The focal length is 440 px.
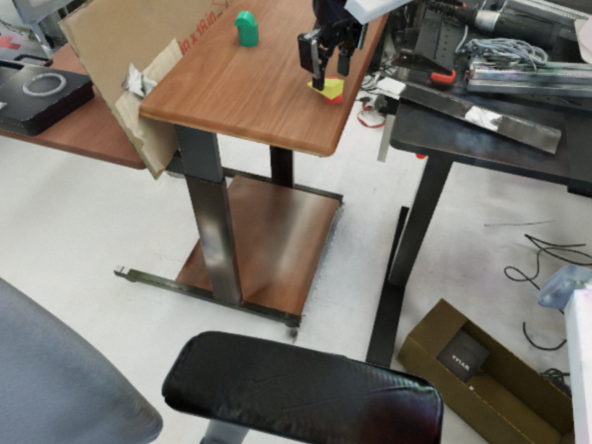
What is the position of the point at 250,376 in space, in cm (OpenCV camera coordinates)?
(-4.1, 13.9, 40.1)

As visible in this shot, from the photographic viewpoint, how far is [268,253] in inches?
56.32

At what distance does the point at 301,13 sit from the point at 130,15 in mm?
391

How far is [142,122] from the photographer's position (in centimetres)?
81.6

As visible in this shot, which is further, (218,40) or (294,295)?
(294,295)

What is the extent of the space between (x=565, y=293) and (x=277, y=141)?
0.468 metres

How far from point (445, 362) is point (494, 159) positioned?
2.269 ft

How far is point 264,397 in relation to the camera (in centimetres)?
38.8

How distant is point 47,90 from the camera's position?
3.135 ft

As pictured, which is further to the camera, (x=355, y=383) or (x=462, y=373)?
(x=462, y=373)

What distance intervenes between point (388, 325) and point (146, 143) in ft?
2.766

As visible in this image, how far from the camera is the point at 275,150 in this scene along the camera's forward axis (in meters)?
1.497

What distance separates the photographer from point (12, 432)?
16.10 inches

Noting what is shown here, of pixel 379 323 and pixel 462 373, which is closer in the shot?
pixel 462 373

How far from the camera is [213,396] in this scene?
0.395m

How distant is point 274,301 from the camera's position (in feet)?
4.337

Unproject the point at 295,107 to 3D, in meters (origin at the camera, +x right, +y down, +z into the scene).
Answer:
(-0.001, -0.200, 0.778)
